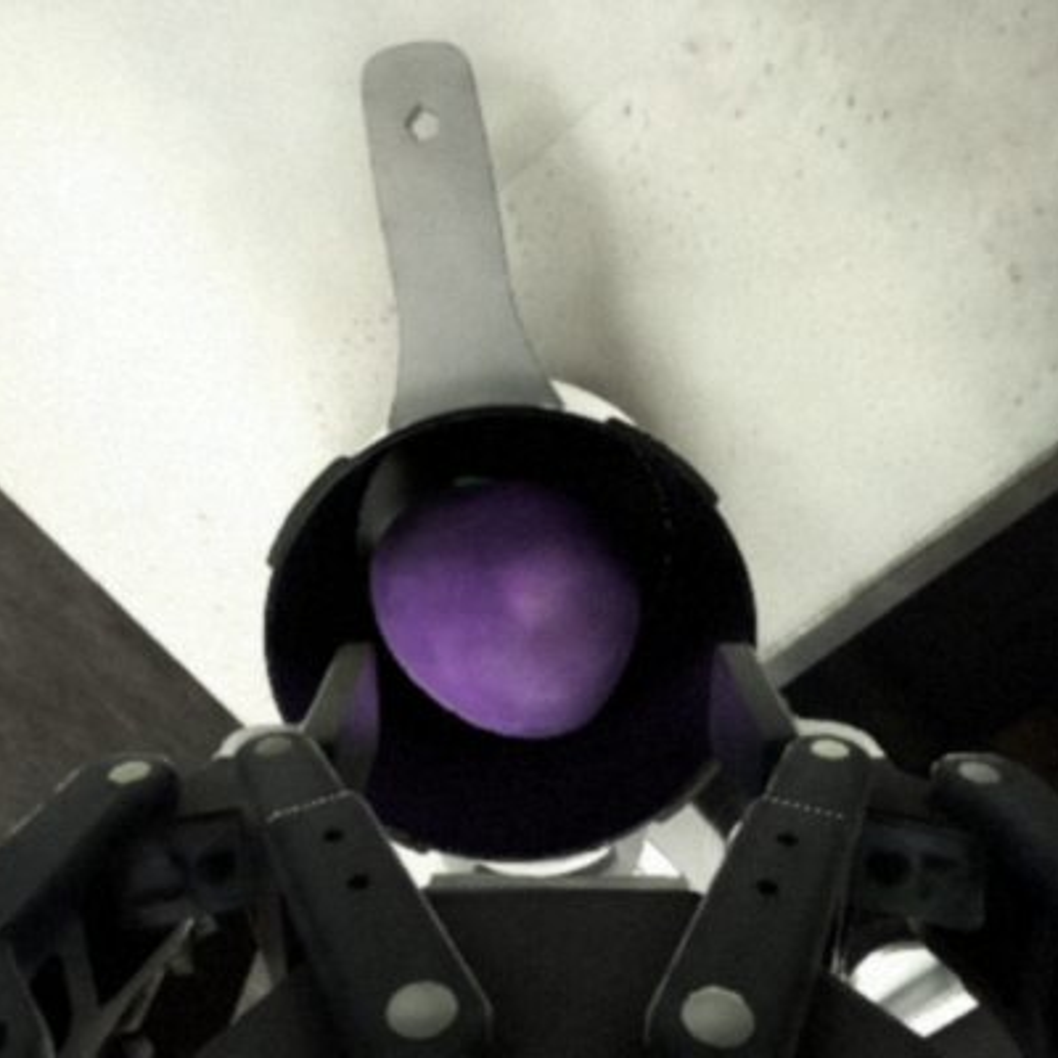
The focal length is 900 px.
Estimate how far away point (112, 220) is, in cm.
25.5
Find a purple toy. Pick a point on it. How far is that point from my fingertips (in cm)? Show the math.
Where the fingertips would meet: at (544, 676), depth ≈ 18.0 cm
Purple toy: at (532, 604), depth ≈ 22.6 cm
Ahead = object depth - fingertip depth = 22.6 - 18.0 = 4.6 cm
Right of the fingertips ≈ -0.2 cm
Down from the fingertips ≈ -1.0 cm
Straight-line distance = sqrt(ahead^2 + right^2 + down^2) = sqrt(4.6^2 + (-0.2)^2 + (-1.0)^2) = 4.7 cm
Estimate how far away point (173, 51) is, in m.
0.24
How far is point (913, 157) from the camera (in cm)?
25.1
